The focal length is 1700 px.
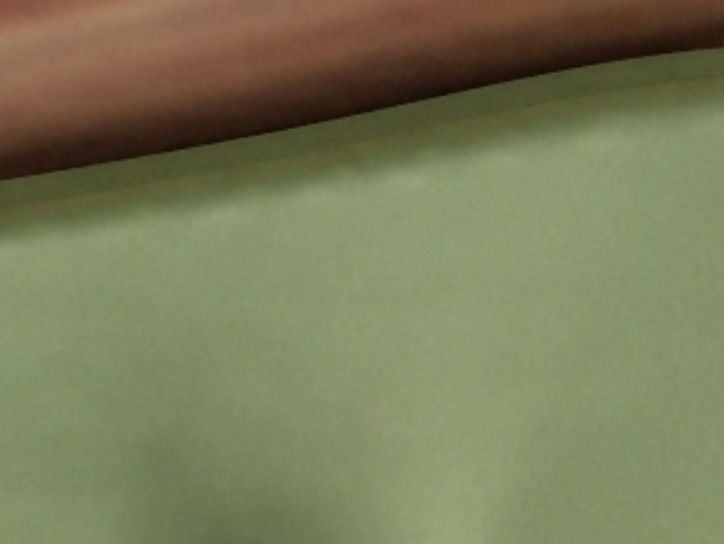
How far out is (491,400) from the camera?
11.9cm

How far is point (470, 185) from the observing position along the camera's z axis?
0.356ft

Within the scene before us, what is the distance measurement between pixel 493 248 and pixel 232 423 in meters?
0.02

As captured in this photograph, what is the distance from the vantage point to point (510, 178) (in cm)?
10.8

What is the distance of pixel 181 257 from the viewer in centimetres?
11.0

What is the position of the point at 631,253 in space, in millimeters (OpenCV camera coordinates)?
(17, -1, 112)

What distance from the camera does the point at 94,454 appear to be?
119 mm

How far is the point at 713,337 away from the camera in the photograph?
117 mm

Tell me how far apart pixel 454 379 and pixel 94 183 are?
28 millimetres

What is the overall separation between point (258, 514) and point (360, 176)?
0.095 feet

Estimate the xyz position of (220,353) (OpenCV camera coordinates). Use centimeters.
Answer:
(-1.0, 0.5, 11.4)

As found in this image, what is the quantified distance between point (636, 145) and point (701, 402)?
0.072 ft

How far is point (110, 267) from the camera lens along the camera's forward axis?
11.0cm

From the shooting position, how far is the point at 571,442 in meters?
0.12

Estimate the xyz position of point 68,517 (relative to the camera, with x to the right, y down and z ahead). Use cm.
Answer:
(-2.1, 1.8, 12.2)

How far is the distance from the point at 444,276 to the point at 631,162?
0.01 m

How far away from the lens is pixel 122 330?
11.3 cm
